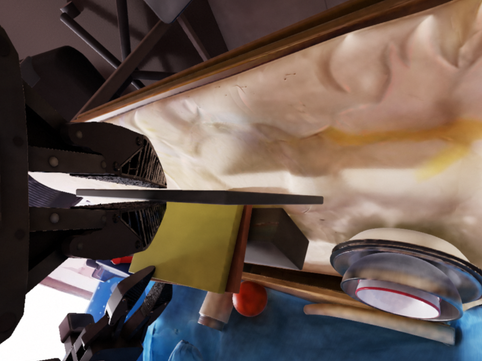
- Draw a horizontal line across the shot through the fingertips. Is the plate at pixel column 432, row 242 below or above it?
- below
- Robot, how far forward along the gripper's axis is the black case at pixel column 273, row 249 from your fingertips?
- 15.6 cm
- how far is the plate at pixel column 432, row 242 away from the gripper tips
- 26.0 cm
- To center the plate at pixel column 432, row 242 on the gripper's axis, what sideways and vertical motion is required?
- right by 24.0 cm; down by 4.7 cm
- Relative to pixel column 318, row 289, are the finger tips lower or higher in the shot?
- higher
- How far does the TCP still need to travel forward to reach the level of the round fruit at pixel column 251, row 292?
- 30.4 cm
